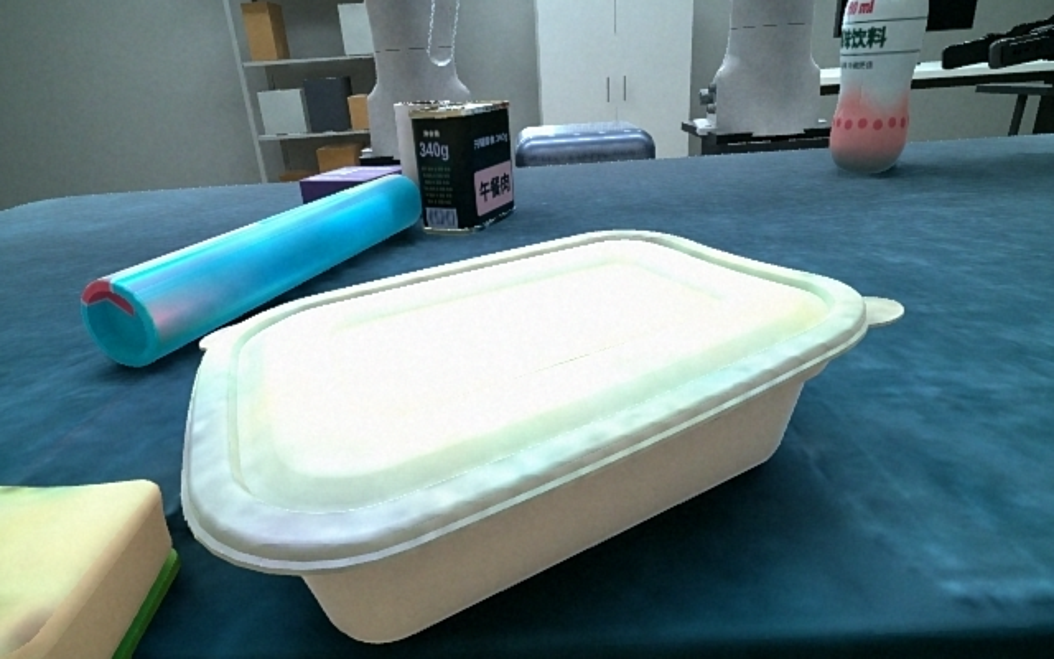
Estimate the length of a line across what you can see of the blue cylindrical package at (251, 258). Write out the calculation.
Physical span ≈ 4.5 cm
Opposite edges: (241, 227), (267, 301)
Apparent span = √((267 − 241)² + (301 − 227)²) = 78 px
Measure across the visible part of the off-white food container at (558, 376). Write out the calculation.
Physical span ≈ 18.4 cm
Opposite edges: (181, 471), (877, 297)
Apparent span = √((877 − 181)² + (471 − 297)²) = 717 px
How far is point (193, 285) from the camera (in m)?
0.32
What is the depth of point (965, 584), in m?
0.16
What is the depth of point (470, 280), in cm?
23.1
